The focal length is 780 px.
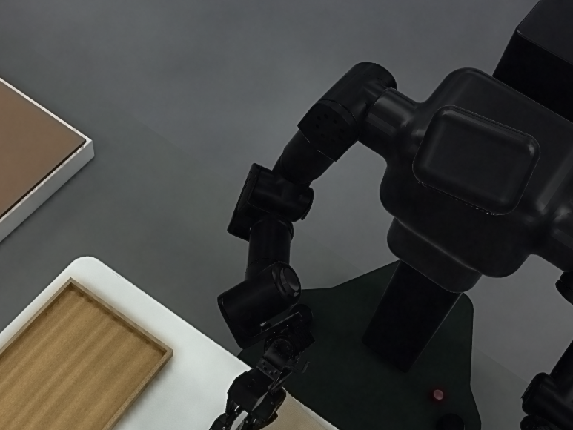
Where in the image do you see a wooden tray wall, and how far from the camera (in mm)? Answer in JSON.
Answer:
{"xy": [138, 329], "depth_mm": 1512}

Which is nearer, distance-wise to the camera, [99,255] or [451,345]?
[451,345]

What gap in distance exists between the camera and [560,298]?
261.9cm

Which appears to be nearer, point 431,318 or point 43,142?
point 431,318

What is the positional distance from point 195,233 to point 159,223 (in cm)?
12.4

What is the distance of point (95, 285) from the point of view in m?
1.579

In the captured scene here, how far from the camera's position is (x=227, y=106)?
288.2cm

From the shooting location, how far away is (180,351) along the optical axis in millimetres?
1526

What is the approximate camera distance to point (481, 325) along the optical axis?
252.9 centimetres

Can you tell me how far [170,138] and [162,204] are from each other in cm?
28.5

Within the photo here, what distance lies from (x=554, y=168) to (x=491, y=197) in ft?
0.539

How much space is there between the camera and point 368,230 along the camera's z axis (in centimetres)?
266.9

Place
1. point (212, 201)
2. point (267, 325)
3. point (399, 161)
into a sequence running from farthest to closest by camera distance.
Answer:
point (212, 201) > point (267, 325) > point (399, 161)

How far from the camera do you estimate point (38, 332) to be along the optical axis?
4.925 ft

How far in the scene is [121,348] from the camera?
59.25 inches

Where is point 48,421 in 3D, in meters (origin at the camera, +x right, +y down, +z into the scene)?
(-0.432, 0.375, 1.412)

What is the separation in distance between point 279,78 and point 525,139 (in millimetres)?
2045

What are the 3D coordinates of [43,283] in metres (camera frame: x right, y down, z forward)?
(-0.757, 0.214, 2.413)
